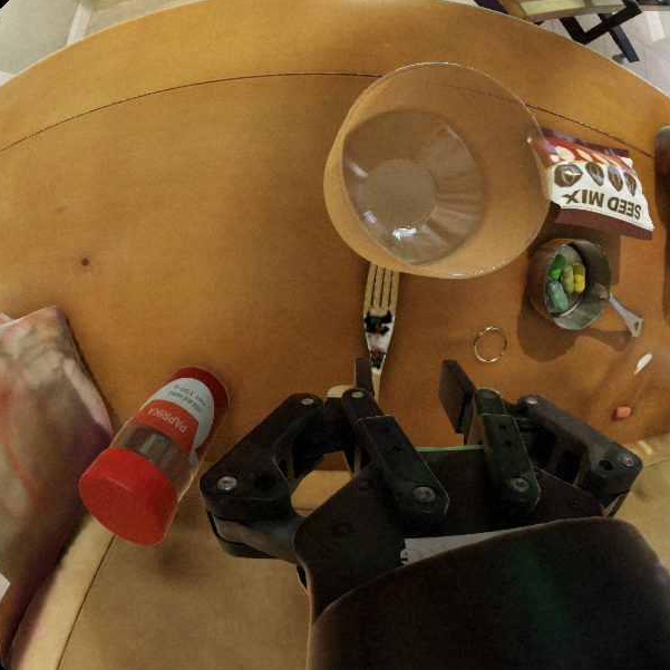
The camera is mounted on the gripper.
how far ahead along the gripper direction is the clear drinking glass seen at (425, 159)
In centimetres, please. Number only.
5.3

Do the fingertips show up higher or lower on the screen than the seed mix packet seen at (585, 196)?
lower

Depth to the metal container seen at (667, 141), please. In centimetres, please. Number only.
16.6

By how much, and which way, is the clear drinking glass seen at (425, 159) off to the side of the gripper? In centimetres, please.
1.8 to the right

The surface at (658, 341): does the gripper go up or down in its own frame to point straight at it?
down

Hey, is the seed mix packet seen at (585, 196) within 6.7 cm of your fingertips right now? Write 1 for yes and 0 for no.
0

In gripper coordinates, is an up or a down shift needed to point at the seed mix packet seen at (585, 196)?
up

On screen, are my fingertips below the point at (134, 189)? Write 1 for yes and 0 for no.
1

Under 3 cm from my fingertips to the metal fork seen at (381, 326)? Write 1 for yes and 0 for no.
0

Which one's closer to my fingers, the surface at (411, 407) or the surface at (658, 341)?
surface at (411, 407)

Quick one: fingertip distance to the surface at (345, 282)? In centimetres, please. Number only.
8.0

